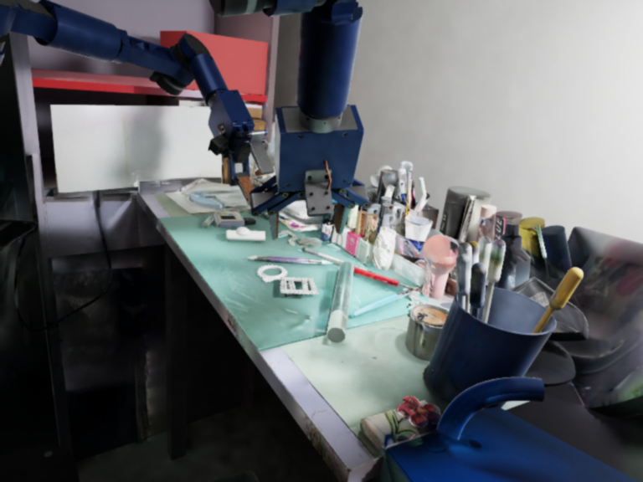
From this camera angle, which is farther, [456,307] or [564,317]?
[564,317]

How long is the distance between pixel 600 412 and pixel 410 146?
2.153ft

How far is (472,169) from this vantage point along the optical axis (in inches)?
33.67

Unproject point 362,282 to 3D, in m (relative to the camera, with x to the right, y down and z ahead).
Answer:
(0.060, 0.061, 0.664)

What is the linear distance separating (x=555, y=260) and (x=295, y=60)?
971 mm

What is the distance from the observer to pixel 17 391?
1.055 meters

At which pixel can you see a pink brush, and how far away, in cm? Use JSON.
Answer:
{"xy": [439, 266], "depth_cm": 60.0}

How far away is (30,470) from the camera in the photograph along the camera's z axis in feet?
2.381

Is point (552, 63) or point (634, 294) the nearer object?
point (634, 294)

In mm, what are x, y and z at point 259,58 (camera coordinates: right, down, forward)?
(-142, -421, 1038)

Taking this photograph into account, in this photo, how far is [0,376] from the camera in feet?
3.356

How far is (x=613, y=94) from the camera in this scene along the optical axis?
64.6 cm

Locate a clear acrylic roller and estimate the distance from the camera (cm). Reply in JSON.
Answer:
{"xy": [336, 317], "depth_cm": 51.8}

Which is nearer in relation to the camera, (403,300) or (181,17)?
(403,300)

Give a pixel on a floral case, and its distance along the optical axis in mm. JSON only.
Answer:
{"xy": [424, 420], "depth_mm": 386}

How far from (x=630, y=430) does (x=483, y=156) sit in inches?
20.66

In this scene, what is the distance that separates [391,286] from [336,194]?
0.211 metres

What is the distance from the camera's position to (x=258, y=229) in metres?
0.826

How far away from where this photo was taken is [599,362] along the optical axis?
1.637 feet

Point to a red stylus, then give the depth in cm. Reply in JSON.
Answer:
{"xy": [378, 276], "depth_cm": 65.6}

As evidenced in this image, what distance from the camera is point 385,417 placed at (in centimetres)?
38.8
